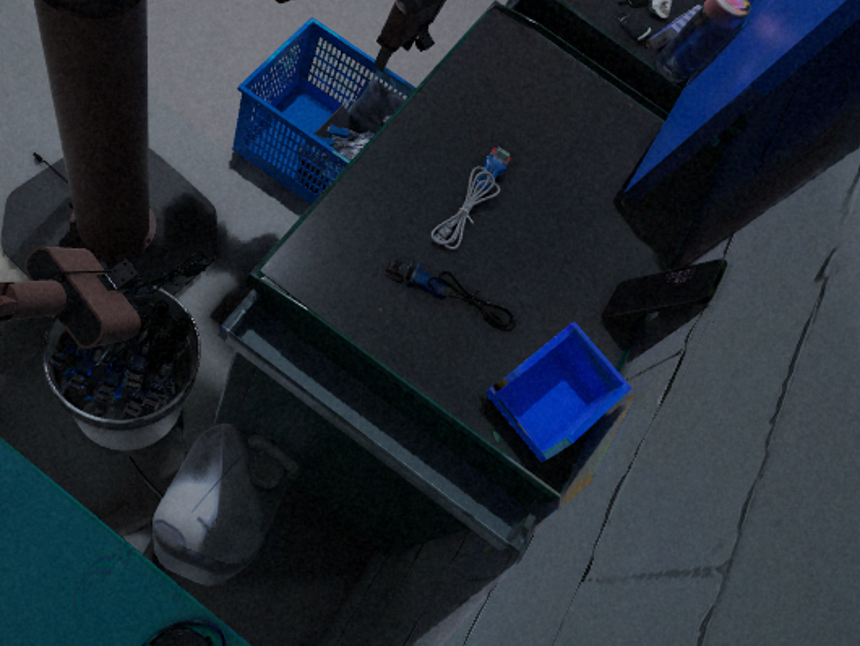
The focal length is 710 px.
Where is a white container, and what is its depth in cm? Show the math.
Location: (236, 486)
Endpoints: (173, 479), (267, 529)
Size in pixels = sqrt((267 - 173)^2 + (529 - 479)^2) = 106 px
Actual size: about 18.6 cm
Distance from the camera = focal length * actual size / size in pixels = 710 * 18.6 / 106 = 124.6 cm
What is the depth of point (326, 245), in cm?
93.2
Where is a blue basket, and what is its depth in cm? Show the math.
Location: (284, 117)
Endpoints: (255, 167), (360, 50)
Size in pixels = sqrt((360 - 255)^2 + (167 - 50)^2) = 157 px
Actual size: about 43.1 cm
Distance from the camera = focal length * actual size / size in pixels = 710 * 43.1 / 157 = 194.9 cm
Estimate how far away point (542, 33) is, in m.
1.21
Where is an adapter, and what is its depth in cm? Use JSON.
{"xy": [137, 289], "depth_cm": 102.1}
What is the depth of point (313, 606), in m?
1.57
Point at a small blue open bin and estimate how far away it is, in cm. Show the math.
Location: (562, 403)
Endpoints: (514, 428), (604, 355)
Size in pixels = sqrt((604 - 514)^2 + (428 - 355)^2) = 116 px
Actual size: about 14.8 cm
Distance from the camera = focal length * actual size / size in pixels = 710 * 14.8 / 116 = 90.6 cm
